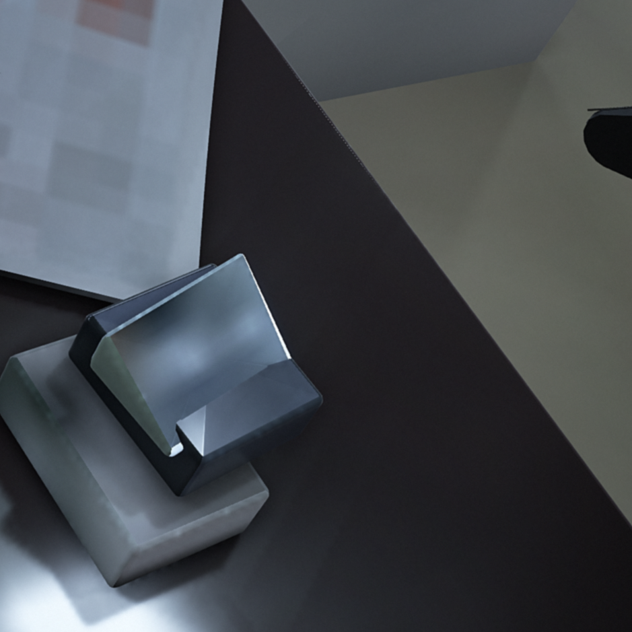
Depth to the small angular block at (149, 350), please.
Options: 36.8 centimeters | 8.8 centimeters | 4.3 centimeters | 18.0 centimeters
36.8 centimeters
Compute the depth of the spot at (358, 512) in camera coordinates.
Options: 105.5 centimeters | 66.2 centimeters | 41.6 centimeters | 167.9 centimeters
41.6 centimeters
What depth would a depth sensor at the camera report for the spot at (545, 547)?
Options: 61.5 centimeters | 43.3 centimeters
43.3 centimeters
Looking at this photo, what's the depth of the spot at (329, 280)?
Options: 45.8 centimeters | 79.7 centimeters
45.8 centimeters
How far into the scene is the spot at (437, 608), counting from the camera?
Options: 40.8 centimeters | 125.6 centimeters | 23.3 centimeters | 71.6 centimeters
40.8 centimeters
